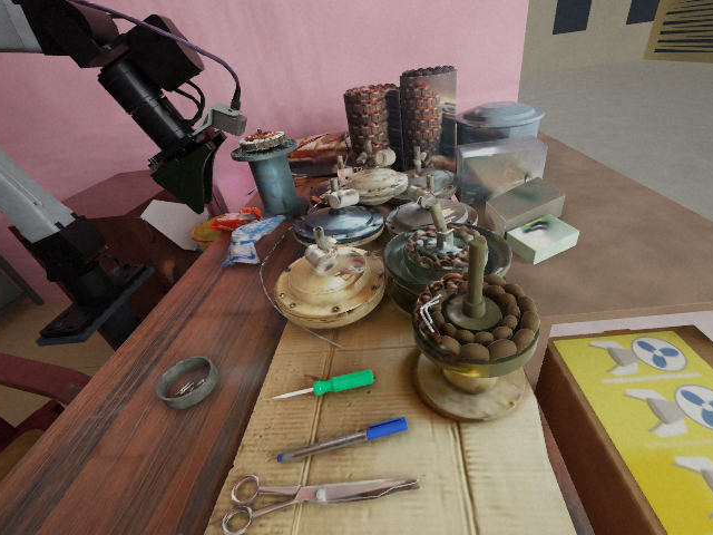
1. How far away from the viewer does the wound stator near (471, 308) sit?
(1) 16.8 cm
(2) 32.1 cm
(2)
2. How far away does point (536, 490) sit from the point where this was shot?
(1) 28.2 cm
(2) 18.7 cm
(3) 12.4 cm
(1)
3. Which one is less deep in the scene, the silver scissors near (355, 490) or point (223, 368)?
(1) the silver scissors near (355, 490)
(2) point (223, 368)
(1)
